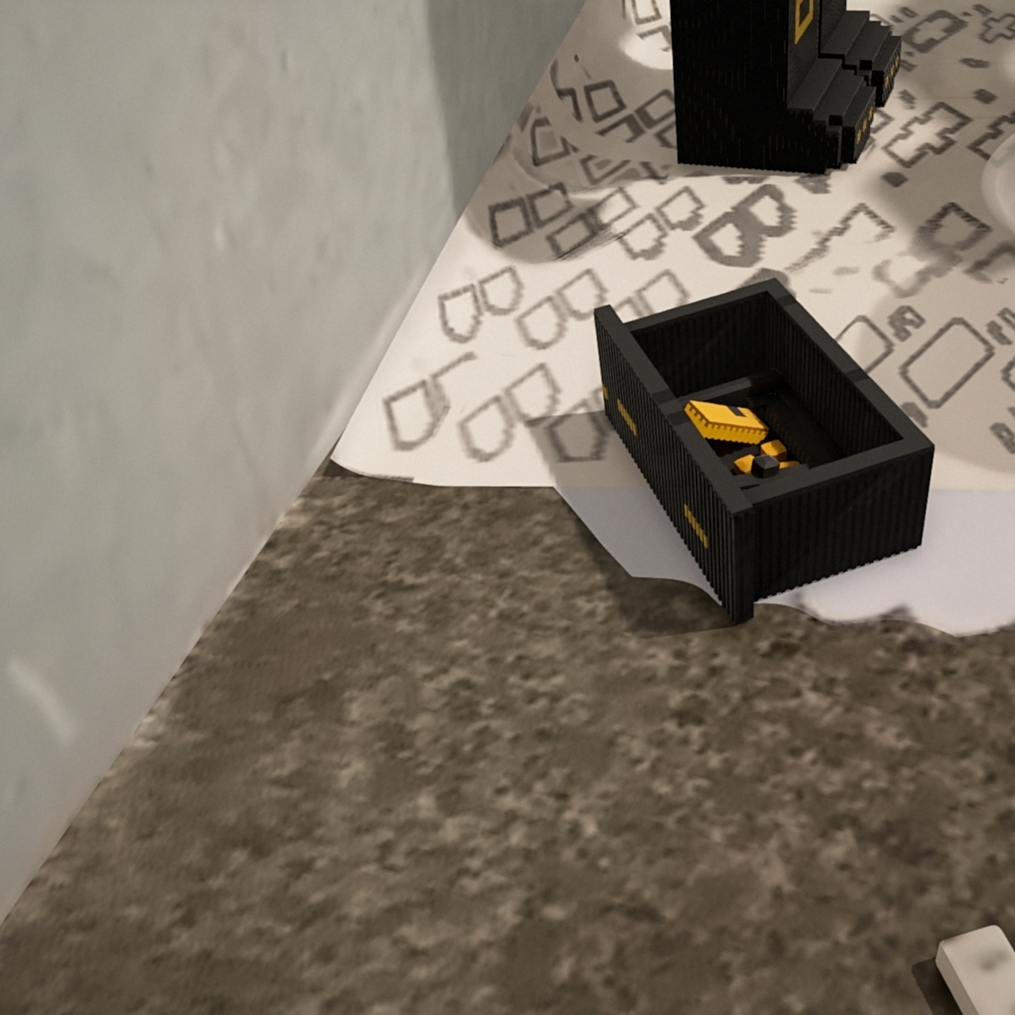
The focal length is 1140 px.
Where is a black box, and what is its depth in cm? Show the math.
Position in the image: (871, 525)
Opposite edges: (652, 491), (858, 365)
Size in the image = √((858 - 652)² + (491 - 365)²) = 241 px
True size ≈ 8.3 cm
Depth = focal length · true size / size in the image = 1140 · 8.3 / 241 = 39.3 cm
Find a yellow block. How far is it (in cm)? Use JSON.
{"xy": [720, 418], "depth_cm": 40.6}
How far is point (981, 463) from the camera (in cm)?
40.5
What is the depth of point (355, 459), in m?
0.455
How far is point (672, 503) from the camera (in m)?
0.397
